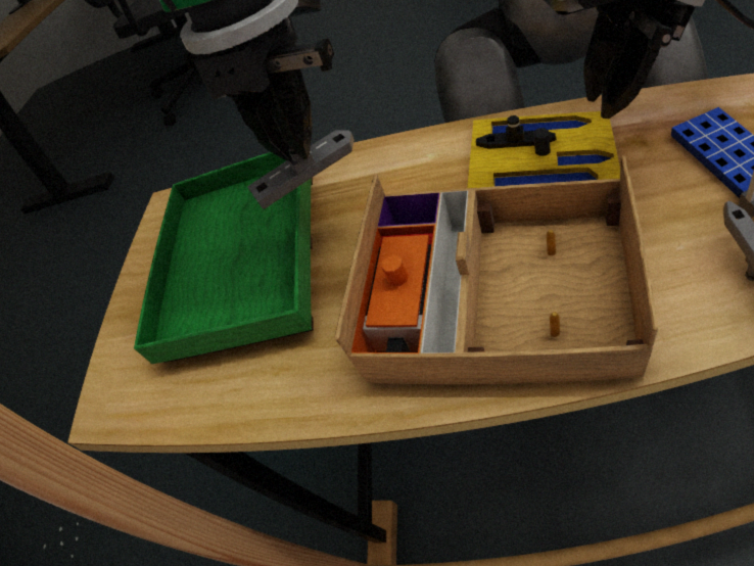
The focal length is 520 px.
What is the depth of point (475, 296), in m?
0.35
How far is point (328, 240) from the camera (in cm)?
42.4
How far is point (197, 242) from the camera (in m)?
0.43
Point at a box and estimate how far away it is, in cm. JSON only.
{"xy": [566, 277], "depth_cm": 35.5}
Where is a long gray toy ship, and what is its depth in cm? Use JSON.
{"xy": [750, 242], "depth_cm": 31.2}
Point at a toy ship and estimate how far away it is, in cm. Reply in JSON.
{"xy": [319, 161], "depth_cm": 35.5}
